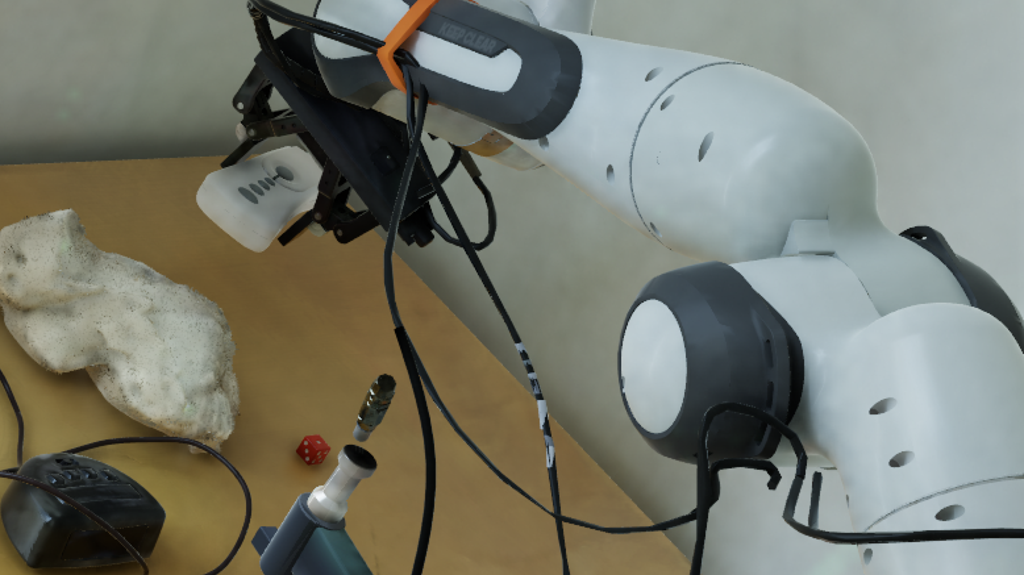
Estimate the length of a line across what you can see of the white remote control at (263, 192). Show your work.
True size ≈ 5.3 cm
Endpoints: (238, 163), (289, 220)
Size in the image = √((289 − 238)² + (220 − 163)²) = 76 px
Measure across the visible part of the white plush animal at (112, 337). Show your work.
True size ≈ 7.9 cm
Endpoints: (89, 374), (155, 272)
Size in the image = √((155 − 89)² + (374 − 272)²) = 121 px
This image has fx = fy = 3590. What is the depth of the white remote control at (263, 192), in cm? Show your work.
Distance from the camera = focal length × true size ÷ size in the image = 3590 × 5.3 ÷ 76 = 250.4 cm
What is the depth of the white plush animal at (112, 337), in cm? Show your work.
Distance from the camera = focal length × true size ÷ size in the image = 3590 × 7.9 ÷ 121 = 234.4 cm
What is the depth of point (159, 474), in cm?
225.1
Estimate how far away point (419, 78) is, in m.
2.064
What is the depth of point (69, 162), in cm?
252.3
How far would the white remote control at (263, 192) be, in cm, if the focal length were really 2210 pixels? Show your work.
Distance from the camera = focal length × true size ÷ size in the image = 2210 × 5.3 ÷ 76 = 154.1 cm
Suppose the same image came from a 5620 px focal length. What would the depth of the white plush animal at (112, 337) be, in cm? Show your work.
Distance from the camera = focal length × true size ÷ size in the image = 5620 × 7.9 ÷ 121 = 366.9 cm
